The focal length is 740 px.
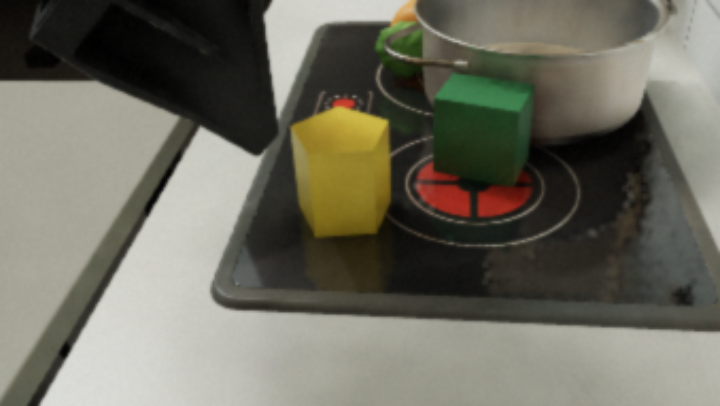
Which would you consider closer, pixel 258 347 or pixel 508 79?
pixel 258 347

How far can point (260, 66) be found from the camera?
239 mm

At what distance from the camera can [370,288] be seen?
27.9 cm

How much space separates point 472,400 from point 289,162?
159 millimetres

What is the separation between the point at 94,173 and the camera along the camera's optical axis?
599mm

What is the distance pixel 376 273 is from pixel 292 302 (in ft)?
0.11

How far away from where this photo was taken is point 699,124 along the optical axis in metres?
0.37

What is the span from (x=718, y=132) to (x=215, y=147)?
0.820 feet

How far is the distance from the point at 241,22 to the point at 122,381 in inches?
4.95

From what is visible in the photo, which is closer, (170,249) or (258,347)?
(258,347)

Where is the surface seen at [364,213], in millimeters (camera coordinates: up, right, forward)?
(-4, 2, 300)

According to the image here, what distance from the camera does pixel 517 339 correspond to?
259 millimetres

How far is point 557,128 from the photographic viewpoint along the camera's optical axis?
34.1 centimetres

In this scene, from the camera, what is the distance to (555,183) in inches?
12.98

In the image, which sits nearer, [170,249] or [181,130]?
[170,249]

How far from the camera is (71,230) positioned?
53.6cm

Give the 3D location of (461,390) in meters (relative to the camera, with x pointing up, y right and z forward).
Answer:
(-0.060, 0.033, 0.242)
